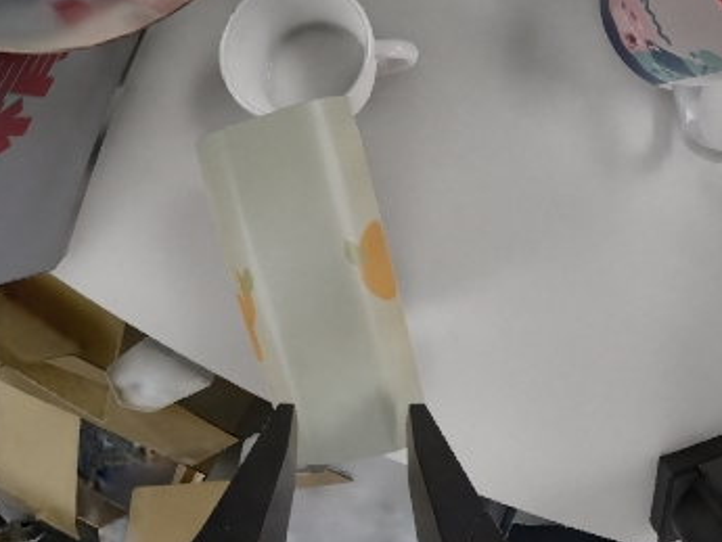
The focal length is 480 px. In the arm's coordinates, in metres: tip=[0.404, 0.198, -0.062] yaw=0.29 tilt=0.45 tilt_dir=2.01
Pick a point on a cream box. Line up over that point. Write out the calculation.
Cream box: at (314, 291)
Spot straight below the gripper: (355, 395)
Gap right in the picture ≈ -0.011 m
Gap up in the picture ≈ 0.029 m
Picture right, in the arm's axes = (cos(yaw), sin(yaw)) = (cos(0.29), sin(0.29)) = (0.958, 0.286)
Picture up, in the arm's axes = (-sin(yaw), cos(yaw)) = (-0.286, 0.958)
Move = gap right · picture right + gap up · picture up = -0.011 · (0.958, 0.286) + 0.029 · (-0.286, 0.958) = (-0.019, 0.025) m
Goal = tip + move = (0.404, 0.198) + (-0.019, 0.025) = (0.385, 0.223) m
Distance to move = √((-0.019)² + 0.025²) = 0.031 m
Already lined up (within 0.02 m)? 0.031 ≥ 0.02, so no
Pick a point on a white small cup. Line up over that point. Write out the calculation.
White small cup: at (271, 32)
Spot straight below the gripper: (355, 395)
Gap right in the picture ≈ -0.047 m
Gap up in the picture ≈ 0.125 m
Picture right, in the arm's axes = (cos(yaw), sin(yaw)) = (cos(0.29), sin(0.29)) = (0.958, 0.286)
Picture up, in the arm's axes = (-sin(yaw), cos(yaw)) = (-0.286, 0.958)
Move = gap right · picture right + gap up · picture up = -0.047 · (0.958, 0.286) + 0.125 · (-0.286, 0.958) = (-0.081, 0.106) m
Goal = tip + move = (0.404, 0.198) + (-0.081, 0.106) = (0.323, 0.304) m
Distance to move = √((-0.081)² + 0.106²) = 0.133 m
Already lined up (within 0.02 m)? 0.133 ≥ 0.02, so no
